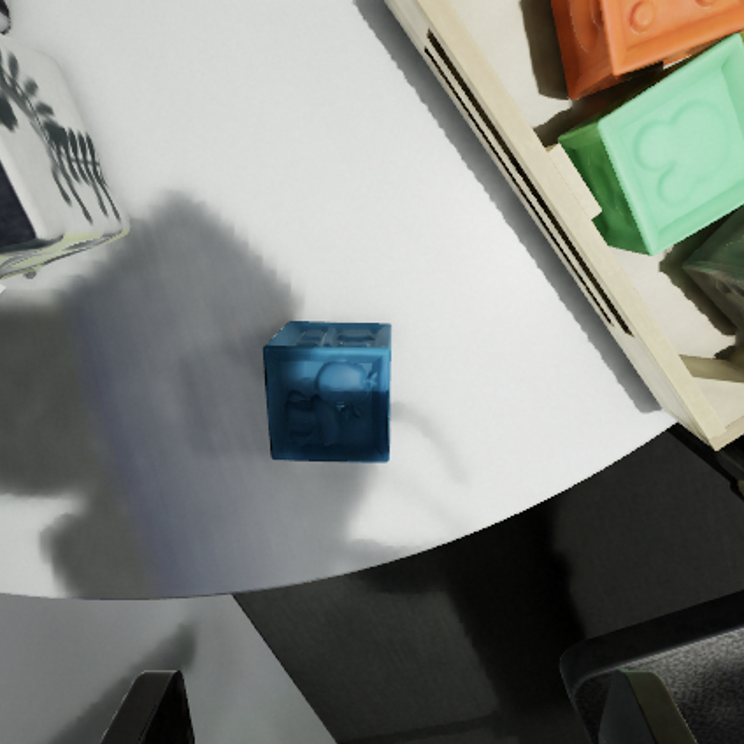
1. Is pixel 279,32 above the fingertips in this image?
Yes
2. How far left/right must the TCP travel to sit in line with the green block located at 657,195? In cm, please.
Right 9.9 cm
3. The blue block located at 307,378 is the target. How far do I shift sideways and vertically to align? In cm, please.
Left 3.8 cm and up 1.4 cm
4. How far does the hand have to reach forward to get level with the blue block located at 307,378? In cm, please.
14.5 cm
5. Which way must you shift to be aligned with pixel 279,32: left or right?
Left
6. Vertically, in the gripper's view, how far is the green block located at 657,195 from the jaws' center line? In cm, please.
Up 8.7 cm
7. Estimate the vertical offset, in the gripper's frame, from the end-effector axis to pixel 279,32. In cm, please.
Up 15.2 cm
